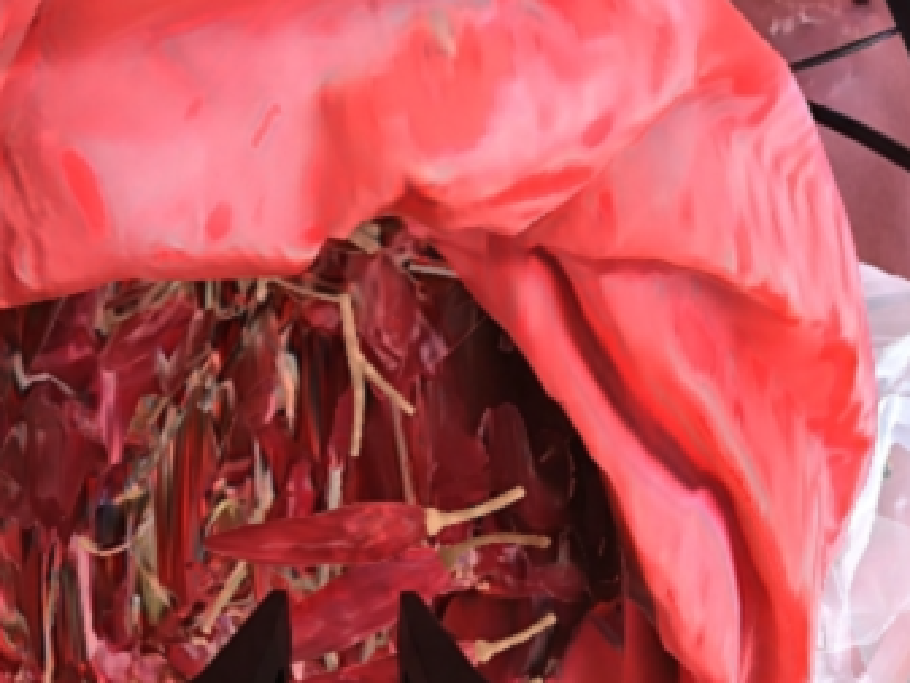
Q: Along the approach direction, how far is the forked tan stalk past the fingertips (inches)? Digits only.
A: 4.3
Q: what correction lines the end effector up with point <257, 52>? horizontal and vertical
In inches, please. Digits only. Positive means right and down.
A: -0.8, -4.3
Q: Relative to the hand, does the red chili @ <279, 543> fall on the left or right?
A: left
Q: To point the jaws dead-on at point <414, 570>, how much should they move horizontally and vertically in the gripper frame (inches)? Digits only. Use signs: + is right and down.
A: 0.9, 2.5
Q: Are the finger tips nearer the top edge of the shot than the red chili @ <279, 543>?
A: no
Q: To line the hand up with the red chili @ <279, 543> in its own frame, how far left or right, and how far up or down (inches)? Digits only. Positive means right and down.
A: -1.0, 1.9
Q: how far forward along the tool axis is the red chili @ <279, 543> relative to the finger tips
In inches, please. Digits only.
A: 3.3
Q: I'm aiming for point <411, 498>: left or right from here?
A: right
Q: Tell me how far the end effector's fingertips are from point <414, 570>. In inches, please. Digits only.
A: 4.3
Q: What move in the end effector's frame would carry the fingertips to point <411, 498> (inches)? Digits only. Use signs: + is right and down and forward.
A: 0.9, 1.9, 4.4
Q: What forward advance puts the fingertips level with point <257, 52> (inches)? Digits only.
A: 2.7
